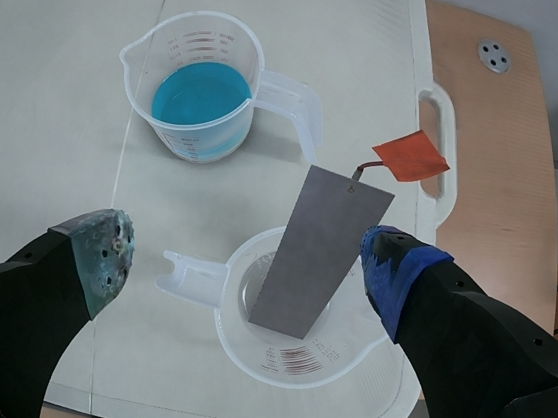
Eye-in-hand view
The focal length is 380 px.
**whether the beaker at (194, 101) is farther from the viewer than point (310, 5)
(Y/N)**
N

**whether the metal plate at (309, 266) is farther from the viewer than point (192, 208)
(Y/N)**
N

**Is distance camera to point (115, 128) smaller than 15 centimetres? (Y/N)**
N

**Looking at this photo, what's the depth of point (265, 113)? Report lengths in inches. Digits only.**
12.2

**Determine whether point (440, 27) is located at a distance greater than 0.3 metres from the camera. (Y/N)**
Y

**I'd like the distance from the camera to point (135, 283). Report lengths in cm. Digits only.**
27.9

